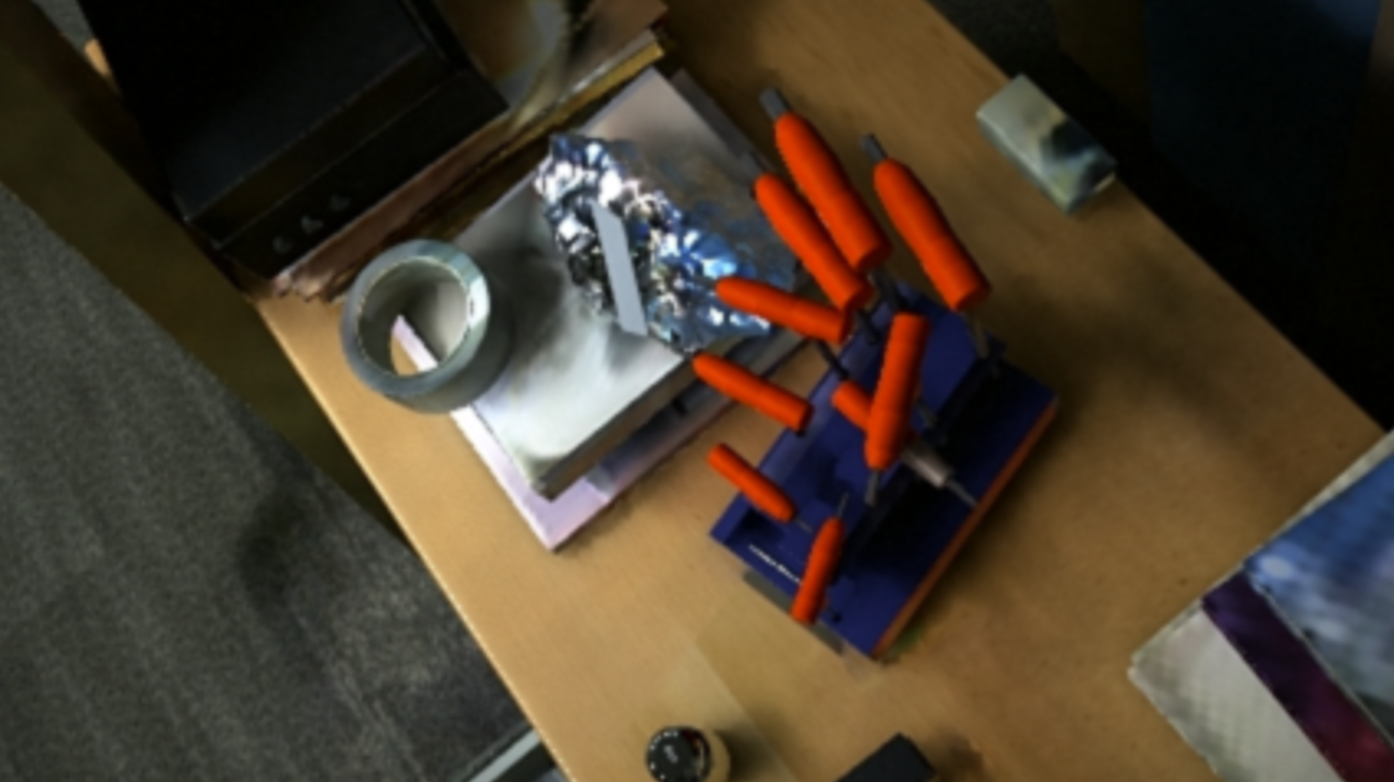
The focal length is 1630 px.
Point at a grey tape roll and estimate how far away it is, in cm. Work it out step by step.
Location: (491, 326)
Edge pixels: (356, 279), (499, 374)
Size in pixels = sqrt((499 - 356)^2 + (374 - 279)^2) = 172 px
Physical size: about 11.2 cm
Distance from the camera = focal length * physical size / size in pixels = 1630 * 11.2 / 172 = 106.1 cm
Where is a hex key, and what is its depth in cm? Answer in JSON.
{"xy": [836, 271], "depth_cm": 83.0}
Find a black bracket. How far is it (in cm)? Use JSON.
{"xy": [899, 760], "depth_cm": 92.6}
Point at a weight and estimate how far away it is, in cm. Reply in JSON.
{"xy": [695, 754], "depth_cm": 94.1}
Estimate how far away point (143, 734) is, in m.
2.201
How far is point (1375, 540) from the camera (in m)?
0.746
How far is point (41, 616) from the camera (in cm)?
231.8
